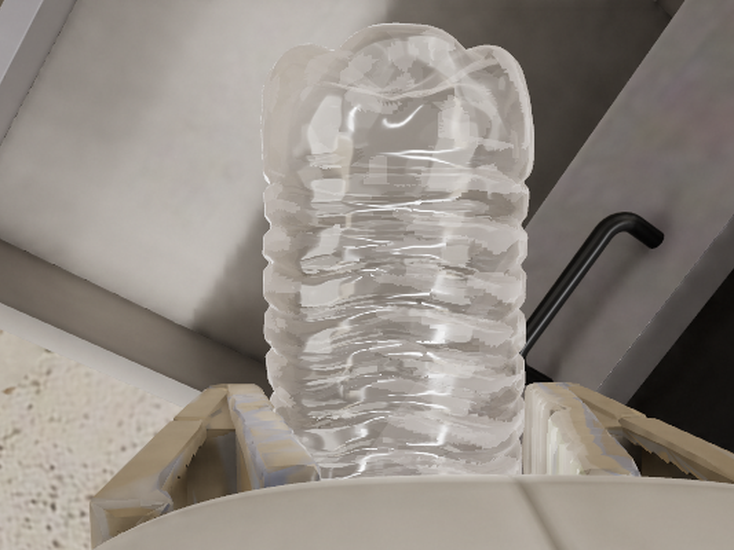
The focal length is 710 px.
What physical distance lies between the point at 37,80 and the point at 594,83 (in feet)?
1.556

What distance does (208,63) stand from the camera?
568 mm

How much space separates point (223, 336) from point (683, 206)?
44.4 cm

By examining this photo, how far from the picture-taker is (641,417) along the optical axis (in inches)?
4.98

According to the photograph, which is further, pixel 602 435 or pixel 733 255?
pixel 733 255

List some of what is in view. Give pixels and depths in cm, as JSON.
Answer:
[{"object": "water bottle", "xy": [357, 245], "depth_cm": 13.7}]

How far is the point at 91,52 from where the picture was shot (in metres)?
0.547

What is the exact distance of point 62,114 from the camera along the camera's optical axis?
1.831 feet

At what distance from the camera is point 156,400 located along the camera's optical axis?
102.7 centimetres

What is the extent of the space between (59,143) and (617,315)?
45.3 centimetres

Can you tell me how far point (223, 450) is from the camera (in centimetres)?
12.0

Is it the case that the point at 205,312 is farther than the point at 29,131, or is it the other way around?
the point at 205,312

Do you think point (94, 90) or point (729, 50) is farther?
point (94, 90)

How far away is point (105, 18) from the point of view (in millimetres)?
541

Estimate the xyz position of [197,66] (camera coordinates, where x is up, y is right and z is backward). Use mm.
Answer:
(168, -137, -567)

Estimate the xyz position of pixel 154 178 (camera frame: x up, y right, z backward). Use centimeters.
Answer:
(8.2, -17.8, -59.1)

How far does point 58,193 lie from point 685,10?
47.6 centimetres

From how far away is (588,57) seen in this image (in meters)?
0.636
